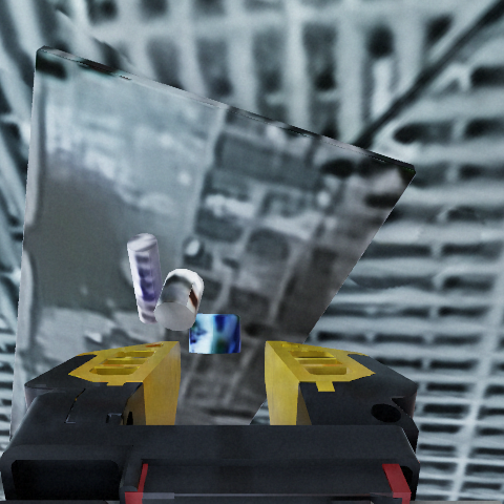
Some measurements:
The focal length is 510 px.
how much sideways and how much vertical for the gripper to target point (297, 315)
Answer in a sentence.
Adjust 27 millimeters right and 11 millimeters up.
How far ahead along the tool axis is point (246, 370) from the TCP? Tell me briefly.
About 24 millimeters, forward only.
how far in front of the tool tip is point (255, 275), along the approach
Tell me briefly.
8 millimeters more.
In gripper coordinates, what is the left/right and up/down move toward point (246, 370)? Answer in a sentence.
You'd move 9 millimeters right and 20 millimeters down.
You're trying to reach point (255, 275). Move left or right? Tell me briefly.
My answer: right.
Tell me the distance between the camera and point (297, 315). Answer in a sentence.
Its depth is about 182 millimeters.
